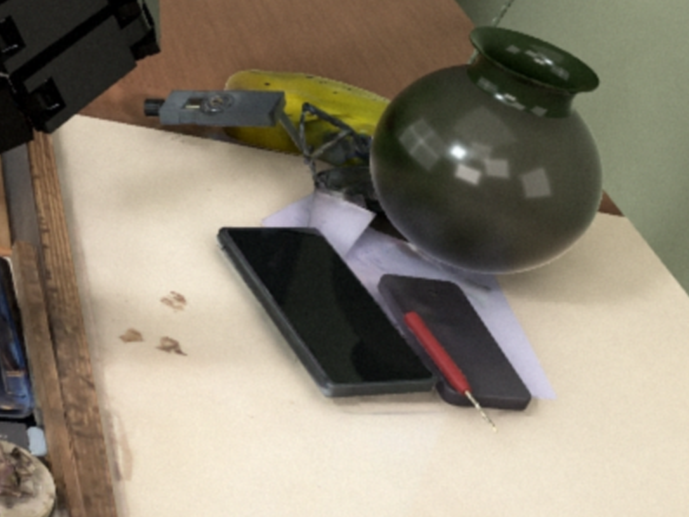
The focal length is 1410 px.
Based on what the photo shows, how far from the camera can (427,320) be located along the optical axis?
0.919m

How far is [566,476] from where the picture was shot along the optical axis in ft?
2.774

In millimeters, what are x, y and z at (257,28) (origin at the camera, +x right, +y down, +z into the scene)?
(-80, -213, 1300)

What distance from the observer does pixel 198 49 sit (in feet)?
3.968

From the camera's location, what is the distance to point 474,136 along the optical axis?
942 mm

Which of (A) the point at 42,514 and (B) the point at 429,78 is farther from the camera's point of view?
(B) the point at 429,78

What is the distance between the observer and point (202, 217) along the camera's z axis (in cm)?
95.7

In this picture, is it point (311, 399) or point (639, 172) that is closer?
point (311, 399)

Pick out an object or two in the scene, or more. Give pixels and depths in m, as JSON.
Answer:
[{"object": "black touchscreen slab", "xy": [297, 281], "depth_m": 0.898}, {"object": "grey clamp", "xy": [247, 101], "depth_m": 1.012}, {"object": "green pot", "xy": [467, 177], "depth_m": 0.939}]

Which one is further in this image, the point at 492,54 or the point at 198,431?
the point at 492,54

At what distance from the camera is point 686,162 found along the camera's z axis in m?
2.278

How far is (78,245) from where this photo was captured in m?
0.871

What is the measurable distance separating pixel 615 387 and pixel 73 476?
0.421 m

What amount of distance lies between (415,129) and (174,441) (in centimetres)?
31.8

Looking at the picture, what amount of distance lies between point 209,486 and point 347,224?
314 millimetres

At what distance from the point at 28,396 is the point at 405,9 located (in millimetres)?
872

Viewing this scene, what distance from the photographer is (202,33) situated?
124.3 centimetres

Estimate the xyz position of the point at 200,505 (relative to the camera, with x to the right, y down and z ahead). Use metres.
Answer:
(-0.072, 0.124, 0.705)
